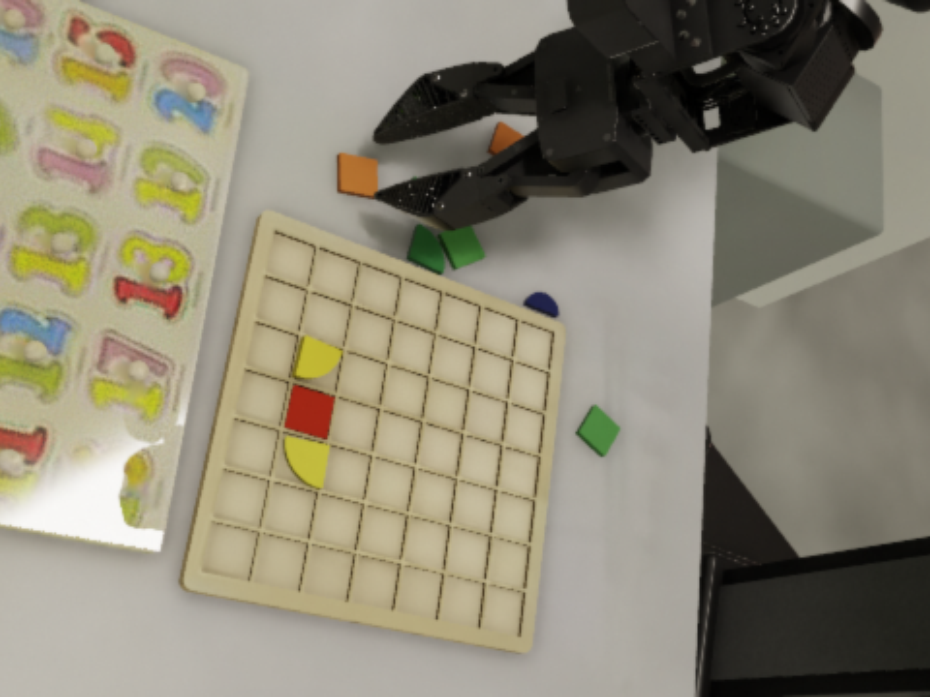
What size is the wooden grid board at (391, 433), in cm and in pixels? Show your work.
True span ≈ 23.0 cm
Opposite edges: (353, 623), (424, 269)
Span in pixels = √((424 - 353)² + (623 - 269)²) = 361 px
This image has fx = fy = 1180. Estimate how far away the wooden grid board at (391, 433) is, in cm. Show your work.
Depth = focal length · true span / span in pixels = 1180 · 23.0 / 361 = 75.2 cm
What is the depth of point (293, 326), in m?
0.71
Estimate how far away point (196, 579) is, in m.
0.64
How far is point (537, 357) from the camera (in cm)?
81.3
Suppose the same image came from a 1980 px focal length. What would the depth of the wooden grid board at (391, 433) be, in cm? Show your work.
Depth = focal length · true span / span in pixels = 1980 · 23.0 / 361 = 126.1 cm
